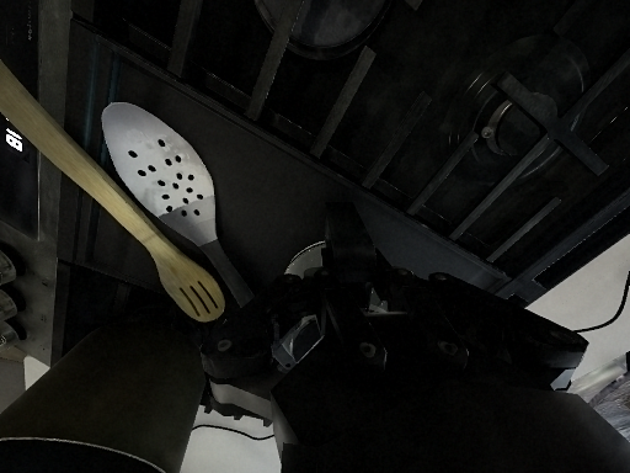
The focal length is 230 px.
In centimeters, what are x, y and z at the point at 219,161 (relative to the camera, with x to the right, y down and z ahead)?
(-8.8, -6.8, 21.3)

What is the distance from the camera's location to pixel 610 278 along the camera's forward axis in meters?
0.33

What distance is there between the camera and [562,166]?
0.879 feet

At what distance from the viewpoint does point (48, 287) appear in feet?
0.98

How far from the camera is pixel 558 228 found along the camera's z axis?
0.875 ft

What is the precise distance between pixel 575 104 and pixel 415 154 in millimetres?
125

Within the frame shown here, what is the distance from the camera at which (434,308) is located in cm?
9.1

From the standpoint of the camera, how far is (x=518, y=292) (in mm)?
295

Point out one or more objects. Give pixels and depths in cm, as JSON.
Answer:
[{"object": "dark-handled utensil", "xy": [122, 126], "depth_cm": 18.3}, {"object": "wooden utensil", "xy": [198, 292], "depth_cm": 27.1}, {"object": "stovetop", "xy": [60, 351], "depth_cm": 32.8}]

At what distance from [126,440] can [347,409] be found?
26.1 cm

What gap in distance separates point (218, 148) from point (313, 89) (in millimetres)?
108

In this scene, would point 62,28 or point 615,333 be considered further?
point 615,333

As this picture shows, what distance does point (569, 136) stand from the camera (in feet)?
0.67

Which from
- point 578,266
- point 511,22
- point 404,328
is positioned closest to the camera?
point 404,328

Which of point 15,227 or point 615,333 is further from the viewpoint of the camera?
point 615,333

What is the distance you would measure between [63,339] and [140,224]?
0.24 m

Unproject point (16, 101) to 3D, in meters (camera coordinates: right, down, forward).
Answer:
(-0.223, -0.101, 0.173)

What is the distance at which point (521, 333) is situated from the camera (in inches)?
3.27
